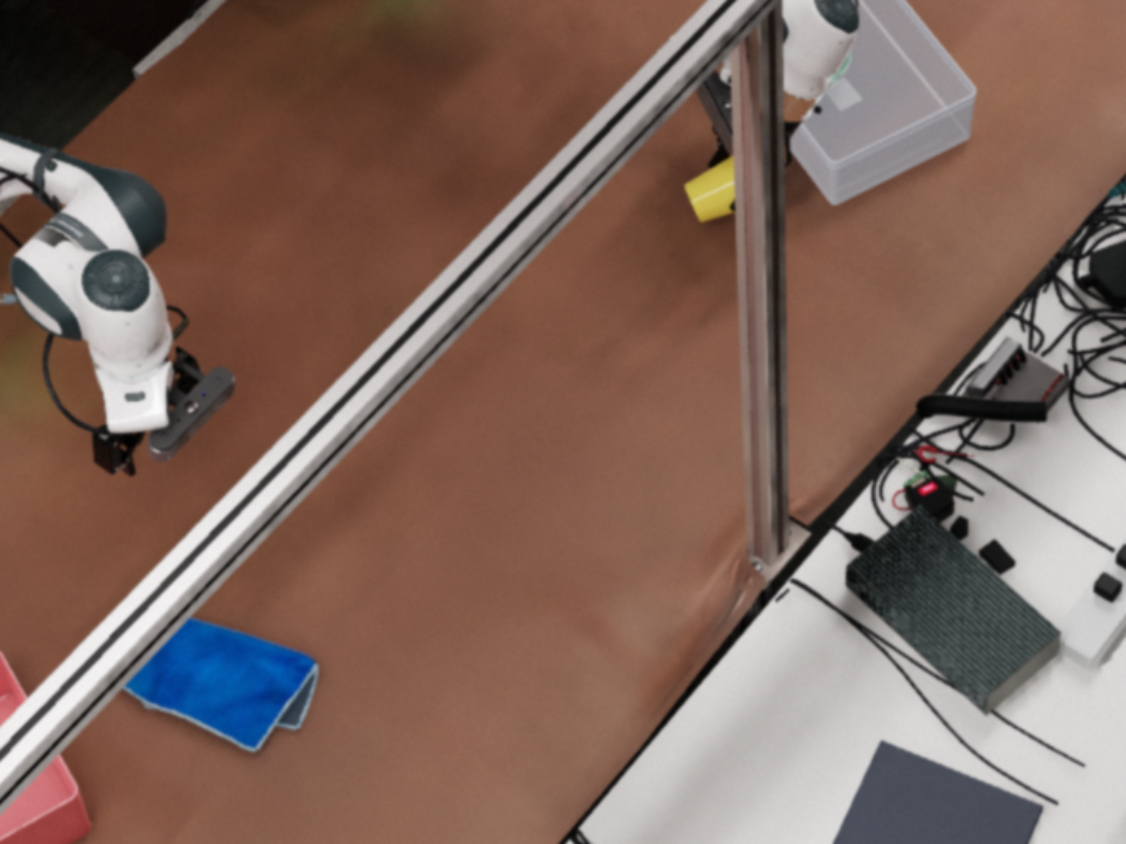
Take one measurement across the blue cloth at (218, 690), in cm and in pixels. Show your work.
Real size ≈ 13.6 cm
Edges: (203, 728), (243, 632)
Size in the image = sqrt((243 - 203)^2 + (728 - 632)^2) = 104 px
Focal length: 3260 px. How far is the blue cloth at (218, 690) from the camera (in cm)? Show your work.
Depth = focal length * real size / size in the image = 3260 * 13.6 / 104 = 426.3 cm
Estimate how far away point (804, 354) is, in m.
4.278
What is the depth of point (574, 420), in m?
4.236
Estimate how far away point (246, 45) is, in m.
4.632
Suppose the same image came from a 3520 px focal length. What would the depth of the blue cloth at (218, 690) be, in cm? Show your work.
Depth = focal length * real size / size in the image = 3520 * 13.6 / 104 = 460.3 cm
